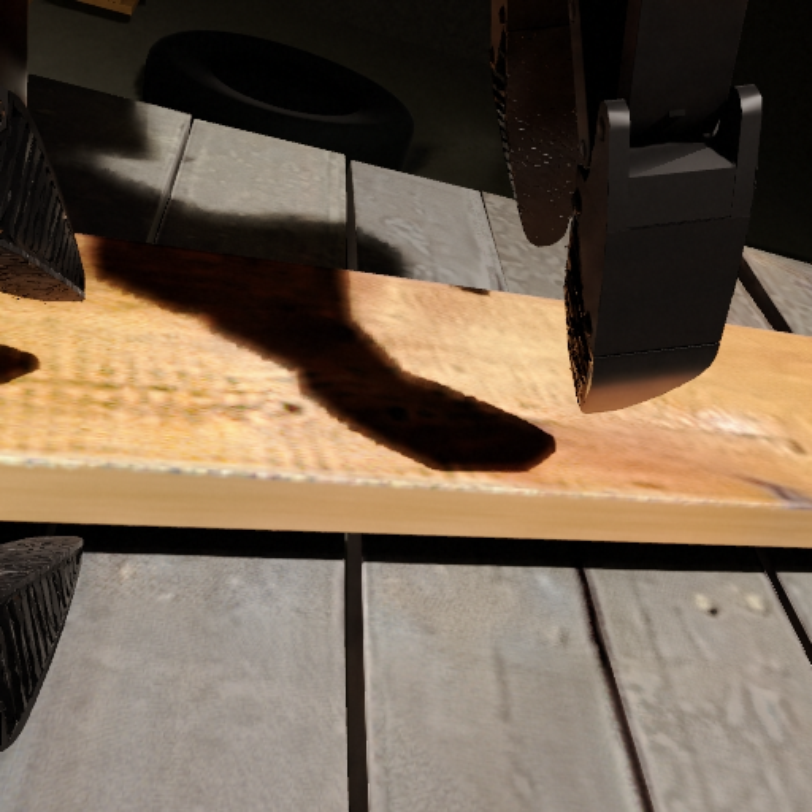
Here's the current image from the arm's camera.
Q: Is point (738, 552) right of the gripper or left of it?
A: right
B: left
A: A
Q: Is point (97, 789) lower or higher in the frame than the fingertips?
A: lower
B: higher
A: A
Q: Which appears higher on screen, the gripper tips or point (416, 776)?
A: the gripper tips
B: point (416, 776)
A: A
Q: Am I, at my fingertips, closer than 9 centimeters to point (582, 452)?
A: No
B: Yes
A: A
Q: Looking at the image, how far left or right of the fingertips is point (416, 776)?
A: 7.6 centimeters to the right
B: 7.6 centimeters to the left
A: A
